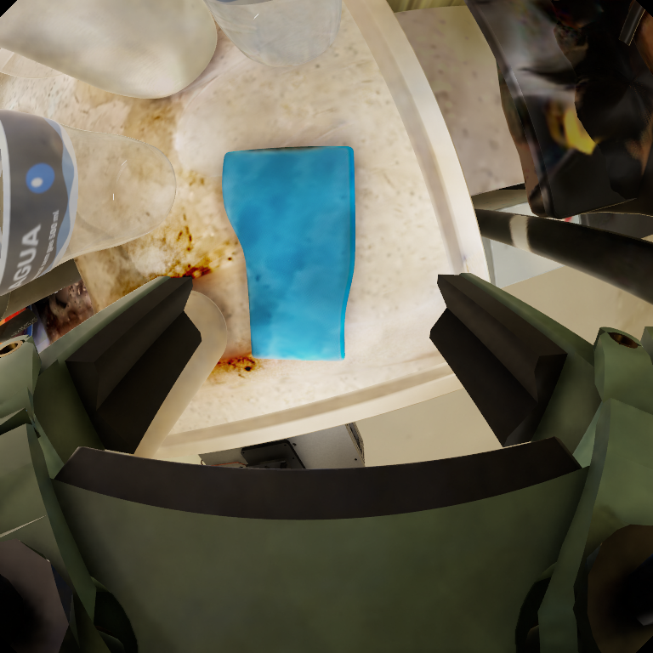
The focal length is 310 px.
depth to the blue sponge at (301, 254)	6.6 in.
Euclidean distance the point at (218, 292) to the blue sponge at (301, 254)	2.9 in.
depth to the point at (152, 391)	2.4 in.
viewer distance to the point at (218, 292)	8.1 in.
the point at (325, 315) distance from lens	7.1 in.
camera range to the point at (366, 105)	6.1 in.
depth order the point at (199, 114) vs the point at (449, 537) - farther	The point at (199, 114).
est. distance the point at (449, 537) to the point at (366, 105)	8.0 in.
